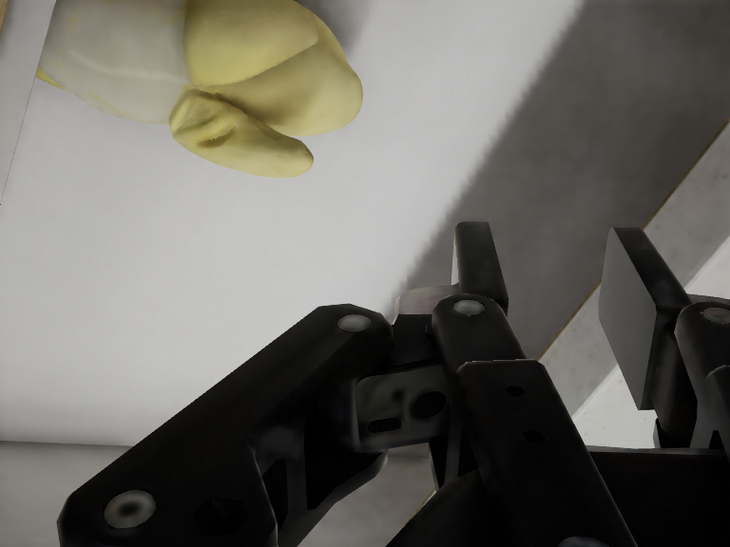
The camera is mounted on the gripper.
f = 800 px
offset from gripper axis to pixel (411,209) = left 2.6 cm / down 8.1 cm
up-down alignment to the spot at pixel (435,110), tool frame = down 2.5 cm
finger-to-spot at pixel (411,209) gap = 25.4 cm
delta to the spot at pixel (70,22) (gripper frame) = left 13.5 cm / up 3.4 cm / forward 9.9 cm
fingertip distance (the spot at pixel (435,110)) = 22.8 cm
